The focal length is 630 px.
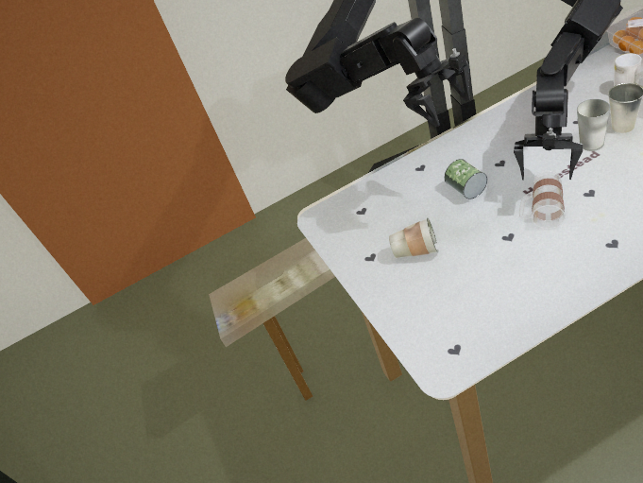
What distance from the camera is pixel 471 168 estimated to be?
1534 millimetres

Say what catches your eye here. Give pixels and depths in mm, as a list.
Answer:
- metal cup [620, 101]: 1581 mm
- grey tumbler [596, 120]: 1490 mm
- cream cup [399, 241]: 1447 mm
- green tin can [455, 178]: 1544 mm
- clear mug [549, 199]: 1397 mm

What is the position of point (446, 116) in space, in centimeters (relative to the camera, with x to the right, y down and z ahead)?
(41.2, -41.1, 208.5)

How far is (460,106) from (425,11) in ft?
1.194

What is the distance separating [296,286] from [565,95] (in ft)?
2.907

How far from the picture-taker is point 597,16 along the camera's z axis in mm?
1447

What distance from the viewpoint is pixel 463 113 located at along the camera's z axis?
2.098m

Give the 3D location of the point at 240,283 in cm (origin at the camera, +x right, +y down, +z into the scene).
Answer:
(-24.6, 12.6, 191.0)

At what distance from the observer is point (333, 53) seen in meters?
1.419

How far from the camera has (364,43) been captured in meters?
1.373

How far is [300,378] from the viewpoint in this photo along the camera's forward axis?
207.7 centimetres

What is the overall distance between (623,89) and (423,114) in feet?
1.927

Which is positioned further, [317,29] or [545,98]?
[317,29]

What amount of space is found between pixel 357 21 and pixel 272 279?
2.518 ft

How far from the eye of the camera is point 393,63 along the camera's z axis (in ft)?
4.481

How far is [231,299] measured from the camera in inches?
73.70

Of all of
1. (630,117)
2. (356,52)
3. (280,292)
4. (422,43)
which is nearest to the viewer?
(422,43)

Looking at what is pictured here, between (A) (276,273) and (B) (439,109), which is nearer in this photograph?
(A) (276,273)
